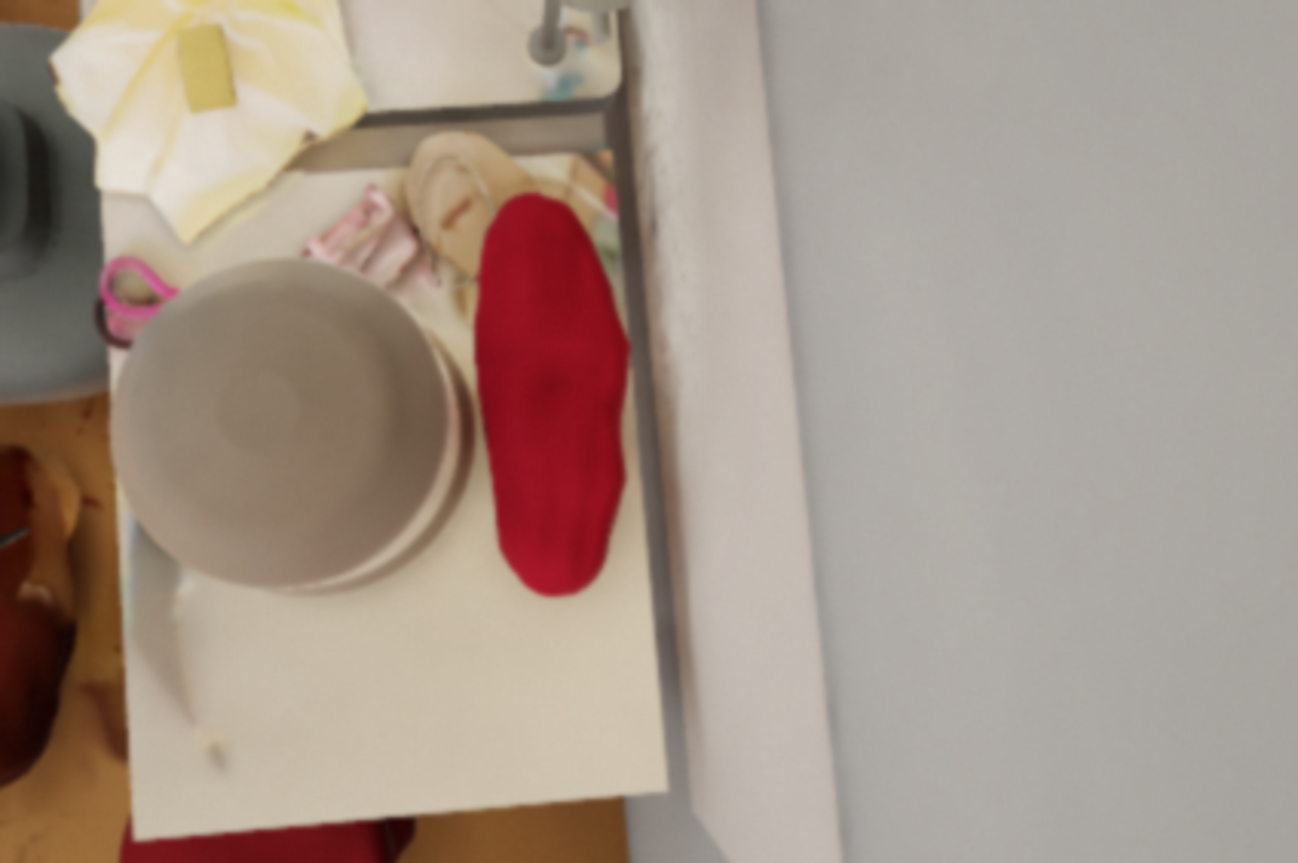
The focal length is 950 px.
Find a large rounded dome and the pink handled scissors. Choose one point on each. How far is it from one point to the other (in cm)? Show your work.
Large rounded dome: pixel (215, 408), depth ≈ 67.0 cm
Pink handled scissors: pixel (139, 310), depth ≈ 92.3 cm
Gap in the image plane ≈ 18.5 cm
Depth gap = 92.3 − 67.0 = 25.3 cm
Distance = √(gap in the image plane² + depth gap²) = √(18.5² + 25.3²) = 31.3 cm
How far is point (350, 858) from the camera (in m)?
1.376
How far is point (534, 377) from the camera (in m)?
0.852
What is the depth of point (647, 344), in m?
1.085
